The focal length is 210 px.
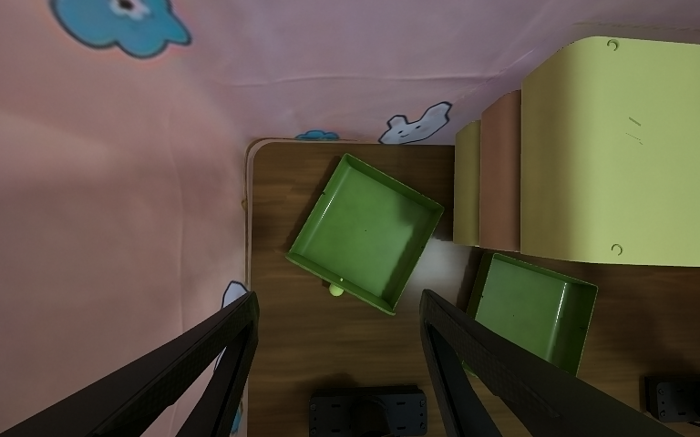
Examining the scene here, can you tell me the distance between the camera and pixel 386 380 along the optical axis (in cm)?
38.3

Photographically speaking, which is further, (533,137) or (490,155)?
(490,155)

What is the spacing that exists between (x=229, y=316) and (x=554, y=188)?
0.27m

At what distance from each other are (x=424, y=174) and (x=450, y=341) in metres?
0.37

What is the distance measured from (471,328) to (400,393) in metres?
0.40

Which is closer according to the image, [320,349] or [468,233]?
[468,233]

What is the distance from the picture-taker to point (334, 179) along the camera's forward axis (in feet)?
1.25

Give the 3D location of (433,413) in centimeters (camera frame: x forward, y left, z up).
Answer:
(38.4, -15.1, -35.3)

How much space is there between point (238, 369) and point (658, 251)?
0.32 meters

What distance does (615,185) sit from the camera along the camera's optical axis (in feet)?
0.58

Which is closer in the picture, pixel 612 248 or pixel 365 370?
pixel 612 248

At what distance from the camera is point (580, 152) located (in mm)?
183

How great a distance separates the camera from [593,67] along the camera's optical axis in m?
0.18

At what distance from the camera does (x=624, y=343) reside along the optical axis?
406 millimetres

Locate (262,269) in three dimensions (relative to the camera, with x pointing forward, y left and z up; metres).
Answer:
(0.382, 0.158, -0.091)

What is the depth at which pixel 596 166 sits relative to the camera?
0.18 meters

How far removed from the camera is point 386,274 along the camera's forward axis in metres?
0.39

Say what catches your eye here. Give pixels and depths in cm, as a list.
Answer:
- green drawer (382,212): 39.4 cm
